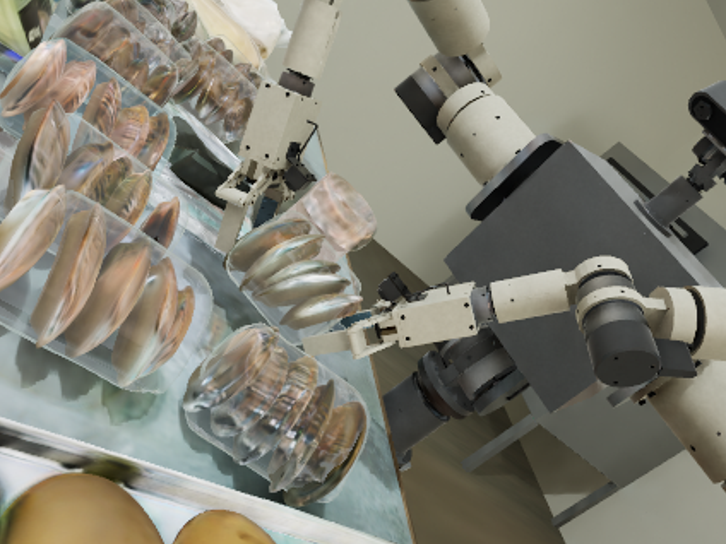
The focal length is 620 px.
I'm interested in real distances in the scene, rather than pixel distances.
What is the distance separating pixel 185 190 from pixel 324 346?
0.292 meters

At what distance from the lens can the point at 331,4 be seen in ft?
2.071

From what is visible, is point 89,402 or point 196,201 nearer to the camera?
point 89,402

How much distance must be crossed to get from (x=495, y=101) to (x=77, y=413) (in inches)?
30.84

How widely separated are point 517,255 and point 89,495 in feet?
2.220

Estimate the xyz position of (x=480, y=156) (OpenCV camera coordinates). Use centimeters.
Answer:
(18.8, -18.6, 97.3)

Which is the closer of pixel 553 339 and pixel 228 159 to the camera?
pixel 553 339

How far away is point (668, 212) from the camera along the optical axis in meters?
0.832

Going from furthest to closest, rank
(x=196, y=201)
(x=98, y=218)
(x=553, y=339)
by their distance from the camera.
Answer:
(x=553, y=339)
(x=196, y=201)
(x=98, y=218)

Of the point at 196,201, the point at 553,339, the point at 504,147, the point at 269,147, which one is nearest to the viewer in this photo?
the point at 269,147

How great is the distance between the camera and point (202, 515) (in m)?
0.422

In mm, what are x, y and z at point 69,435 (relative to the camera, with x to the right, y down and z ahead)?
(-202, 112, 435)

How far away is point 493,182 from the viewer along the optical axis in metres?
0.924

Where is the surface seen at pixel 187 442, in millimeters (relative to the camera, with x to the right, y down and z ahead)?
(-144, 140, 517)

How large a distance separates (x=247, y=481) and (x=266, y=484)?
23 mm

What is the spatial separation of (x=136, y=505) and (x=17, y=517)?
2.75 inches

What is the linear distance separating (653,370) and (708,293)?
9.7 cm

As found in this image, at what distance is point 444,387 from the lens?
39.08 inches

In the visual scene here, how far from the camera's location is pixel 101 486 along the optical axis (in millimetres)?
374

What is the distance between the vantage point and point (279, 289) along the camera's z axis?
2.097 ft

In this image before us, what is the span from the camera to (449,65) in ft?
3.377

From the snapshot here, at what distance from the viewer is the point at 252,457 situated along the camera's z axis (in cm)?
51.1

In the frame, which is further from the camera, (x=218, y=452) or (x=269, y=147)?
(x=269, y=147)
